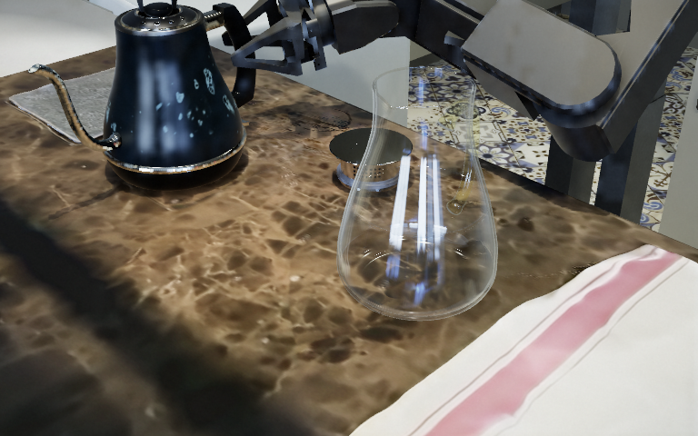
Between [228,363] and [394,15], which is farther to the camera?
[394,15]

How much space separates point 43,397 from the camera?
0.630m

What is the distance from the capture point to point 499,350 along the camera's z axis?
2.204ft

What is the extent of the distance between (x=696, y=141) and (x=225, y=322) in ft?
5.783

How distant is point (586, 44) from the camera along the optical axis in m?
0.808

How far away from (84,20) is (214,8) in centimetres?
105.1

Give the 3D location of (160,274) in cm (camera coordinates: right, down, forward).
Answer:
(-17.3, 5.2, 76.5)

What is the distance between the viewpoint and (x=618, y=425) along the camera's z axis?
0.600 metres

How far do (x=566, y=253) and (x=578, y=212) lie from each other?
0.082m

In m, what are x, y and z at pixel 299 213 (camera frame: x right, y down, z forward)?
(-0.051, -0.005, 0.857)

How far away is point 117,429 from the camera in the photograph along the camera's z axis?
60.2 centimetres

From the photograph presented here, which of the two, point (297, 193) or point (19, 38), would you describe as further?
point (19, 38)

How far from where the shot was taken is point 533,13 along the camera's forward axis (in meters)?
0.848

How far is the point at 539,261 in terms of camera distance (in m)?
0.780

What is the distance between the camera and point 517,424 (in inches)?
23.69

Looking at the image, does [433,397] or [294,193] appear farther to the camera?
[294,193]
